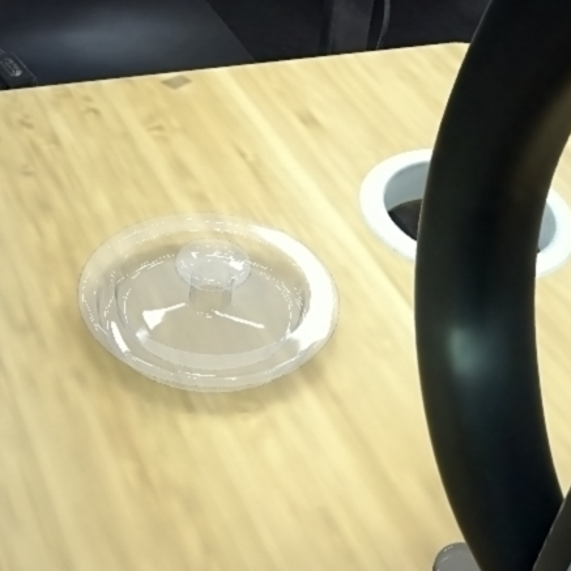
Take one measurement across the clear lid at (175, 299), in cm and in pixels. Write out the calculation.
Actual size ≈ 9.0 cm
Edges: (77, 293), (339, 311)
Size in the image = √((339 − 77)² + (311 − 293)²) = 263 px
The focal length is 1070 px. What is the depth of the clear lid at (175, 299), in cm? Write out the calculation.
Distance = focal length × actual size / size in the image = 1070 × 9.0 / 263 = 36.6 cm
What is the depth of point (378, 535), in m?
0.325
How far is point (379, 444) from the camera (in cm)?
35.3
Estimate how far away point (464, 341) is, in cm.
24.0
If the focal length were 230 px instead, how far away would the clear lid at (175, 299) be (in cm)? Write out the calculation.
Distance = focal length × actual size / size in the image = 230 × 9.0 / 263 = 7.9 cm
